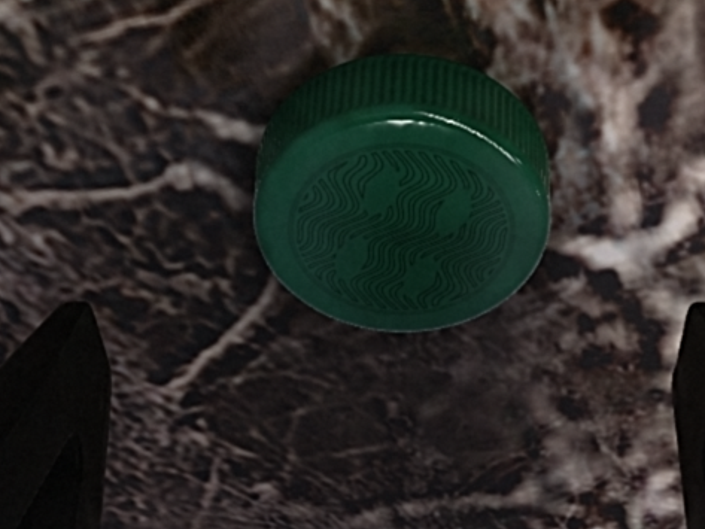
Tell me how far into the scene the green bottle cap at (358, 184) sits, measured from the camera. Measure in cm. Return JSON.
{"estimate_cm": 13.2}
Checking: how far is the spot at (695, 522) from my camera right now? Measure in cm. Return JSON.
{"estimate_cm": 11.4}
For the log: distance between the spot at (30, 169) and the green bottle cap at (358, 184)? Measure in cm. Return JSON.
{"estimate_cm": 4.8}
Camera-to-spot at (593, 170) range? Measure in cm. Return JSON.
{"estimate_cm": 14.3}
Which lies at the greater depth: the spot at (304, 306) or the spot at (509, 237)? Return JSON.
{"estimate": "spot at (304, 306)"}
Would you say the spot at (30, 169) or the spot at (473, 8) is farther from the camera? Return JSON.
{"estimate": "spot at (30, 169)"}
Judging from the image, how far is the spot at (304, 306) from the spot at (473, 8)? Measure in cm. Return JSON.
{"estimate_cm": 5.7}
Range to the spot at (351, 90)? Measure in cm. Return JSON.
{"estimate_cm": 13.0}
